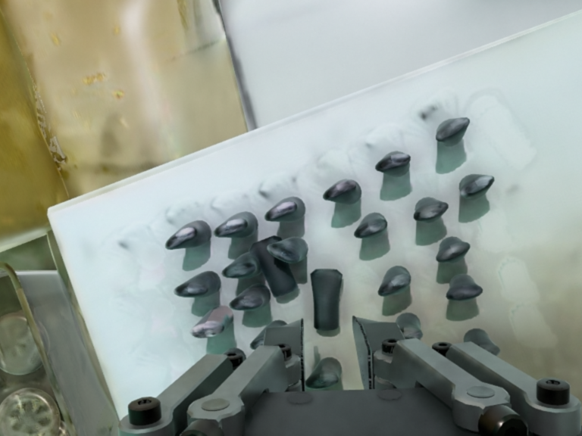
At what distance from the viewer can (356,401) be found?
136 mm

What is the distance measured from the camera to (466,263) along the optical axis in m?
0.254

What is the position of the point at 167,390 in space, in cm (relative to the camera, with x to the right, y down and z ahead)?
(-2.6, 3.6, 13.2)

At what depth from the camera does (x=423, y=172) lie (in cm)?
25.6

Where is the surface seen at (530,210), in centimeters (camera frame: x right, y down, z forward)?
(9.6, -0.3, 25.0)

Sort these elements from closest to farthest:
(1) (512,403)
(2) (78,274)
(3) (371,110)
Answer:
(1) (512,403), (3) (371,110), (2) (78,274)

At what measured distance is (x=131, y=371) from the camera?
0.283m

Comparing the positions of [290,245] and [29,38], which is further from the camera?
[29,38]

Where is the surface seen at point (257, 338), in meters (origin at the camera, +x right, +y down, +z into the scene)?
(-0.013, 0.048, 0.248)

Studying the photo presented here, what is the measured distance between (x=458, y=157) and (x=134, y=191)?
0.139m

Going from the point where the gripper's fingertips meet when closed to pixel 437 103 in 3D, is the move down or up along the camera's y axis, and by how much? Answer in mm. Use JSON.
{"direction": "up", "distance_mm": 86}

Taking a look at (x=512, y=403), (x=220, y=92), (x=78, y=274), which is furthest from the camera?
(x=220, y=92)

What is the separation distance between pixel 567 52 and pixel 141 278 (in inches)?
7.96

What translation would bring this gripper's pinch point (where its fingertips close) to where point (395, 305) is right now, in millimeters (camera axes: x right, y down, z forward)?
(30, -3, 25)

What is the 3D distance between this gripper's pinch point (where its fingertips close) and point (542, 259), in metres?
0.092

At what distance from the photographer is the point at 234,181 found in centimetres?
27.0

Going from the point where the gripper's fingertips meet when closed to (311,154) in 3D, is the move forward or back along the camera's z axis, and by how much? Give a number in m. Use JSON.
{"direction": "forward", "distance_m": 0.030}

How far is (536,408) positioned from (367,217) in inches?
5.40

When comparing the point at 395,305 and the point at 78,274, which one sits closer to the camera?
the point at 395,305

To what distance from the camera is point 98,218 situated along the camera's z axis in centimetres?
28.2

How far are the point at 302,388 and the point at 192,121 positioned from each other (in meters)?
0.229

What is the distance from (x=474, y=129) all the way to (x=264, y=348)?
14.5cm

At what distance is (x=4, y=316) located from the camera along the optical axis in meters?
0.379

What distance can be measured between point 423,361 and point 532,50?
162 millimetres

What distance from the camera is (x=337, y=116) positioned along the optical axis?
10.31 inches

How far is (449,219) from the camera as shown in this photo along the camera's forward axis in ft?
0.837

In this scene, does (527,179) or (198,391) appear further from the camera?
(527,179)
